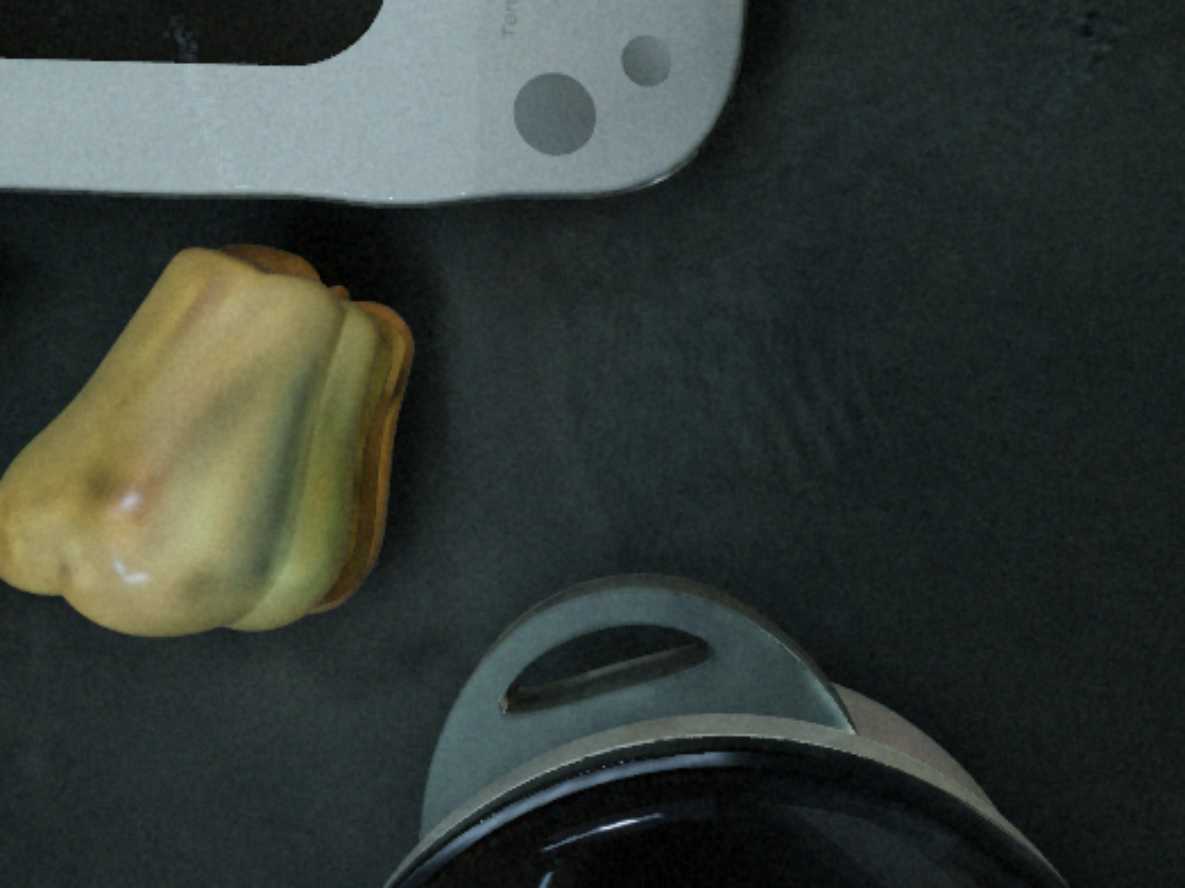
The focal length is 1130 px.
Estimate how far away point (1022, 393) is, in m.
0.199
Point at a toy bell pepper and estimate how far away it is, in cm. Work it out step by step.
Position in the image: (186, 522)
Edge pixels: (137, 636), (249, 261)
Size in the image = √((249 - 137)² + (636 - 261)²) = 391 px
Actual size ≈ 5.4 cm
Distance from the camera = focal length · actual size / size in the image = 1130 · 5.4 / 391 = 15.6 cm
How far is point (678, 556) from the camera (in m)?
0.200
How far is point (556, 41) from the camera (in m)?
0.171
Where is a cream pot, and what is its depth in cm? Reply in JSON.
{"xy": [481, 760], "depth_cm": 15.1}
